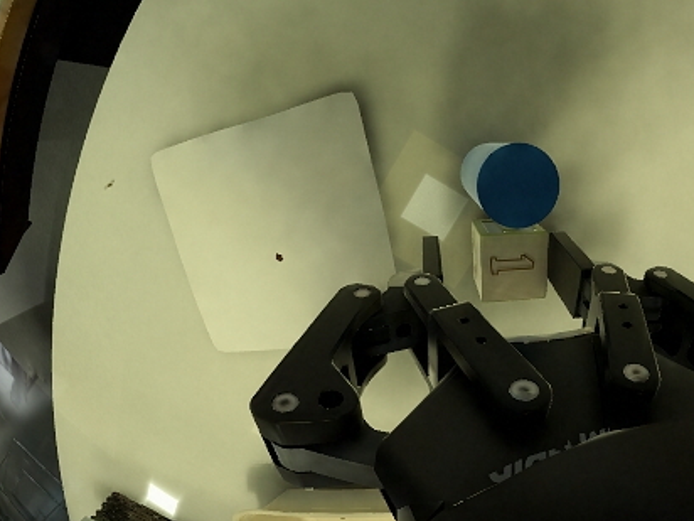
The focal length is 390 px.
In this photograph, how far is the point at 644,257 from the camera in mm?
167

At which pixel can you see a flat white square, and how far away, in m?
(293,240), 0.199 m

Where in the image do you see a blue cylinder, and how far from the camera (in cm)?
(494, 181), 11.7 cm

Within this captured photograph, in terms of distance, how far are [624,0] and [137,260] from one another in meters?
0.32

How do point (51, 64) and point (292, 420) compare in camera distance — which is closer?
point (292, 420)

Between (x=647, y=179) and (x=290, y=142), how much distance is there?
0.605ft

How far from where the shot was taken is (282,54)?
17.4 centimetres

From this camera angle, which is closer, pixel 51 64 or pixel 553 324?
pixel 553 324

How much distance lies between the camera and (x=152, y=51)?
0.613 ft

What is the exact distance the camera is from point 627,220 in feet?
0.54

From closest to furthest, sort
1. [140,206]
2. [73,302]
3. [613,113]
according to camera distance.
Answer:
1. [613,113]
2. [140,206]
3. [73,302]

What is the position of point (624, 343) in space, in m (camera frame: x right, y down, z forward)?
(0.062, 0.021, 0.073)

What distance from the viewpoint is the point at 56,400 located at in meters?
0.30

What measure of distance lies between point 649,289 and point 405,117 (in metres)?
0.13

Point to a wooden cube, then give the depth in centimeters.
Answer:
(496,265), 15.4 centimeters

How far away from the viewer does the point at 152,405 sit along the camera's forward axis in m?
0.26

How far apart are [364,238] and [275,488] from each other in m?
0.21

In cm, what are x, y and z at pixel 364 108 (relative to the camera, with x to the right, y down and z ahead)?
(0.7, -7.1, 17.5)

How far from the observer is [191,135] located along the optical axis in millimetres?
196

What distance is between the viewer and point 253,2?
16.9 cm
